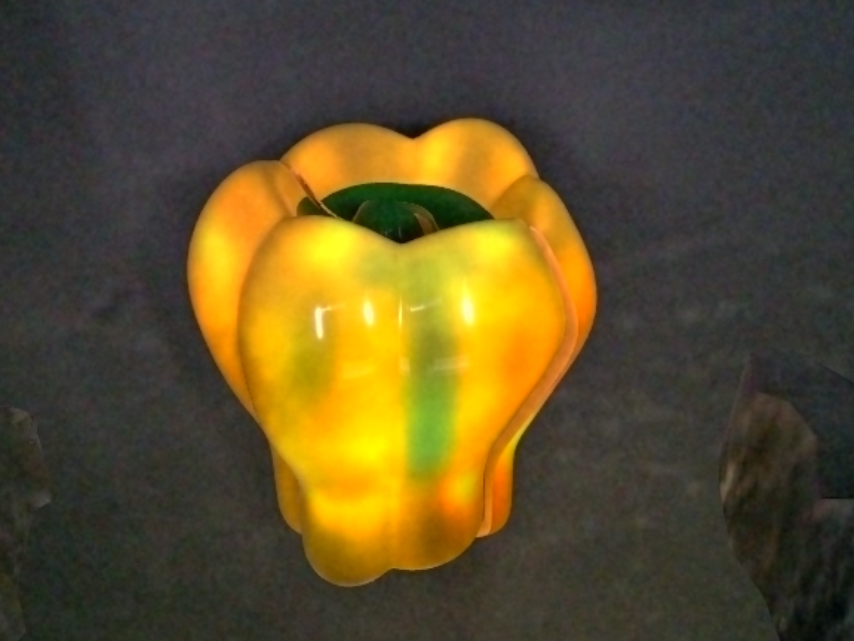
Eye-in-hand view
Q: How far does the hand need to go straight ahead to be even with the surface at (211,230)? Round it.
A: 3 cm in the pointing direction.
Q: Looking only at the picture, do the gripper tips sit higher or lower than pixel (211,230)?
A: In the picture, the gripper tips appear lower than pixel (211,230).
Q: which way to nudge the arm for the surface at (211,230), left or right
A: Looks like left.
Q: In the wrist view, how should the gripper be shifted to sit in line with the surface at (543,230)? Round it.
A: Adjust 2 cm right and 1 cm up.
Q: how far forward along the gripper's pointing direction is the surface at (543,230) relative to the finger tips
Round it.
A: About 3 cm.
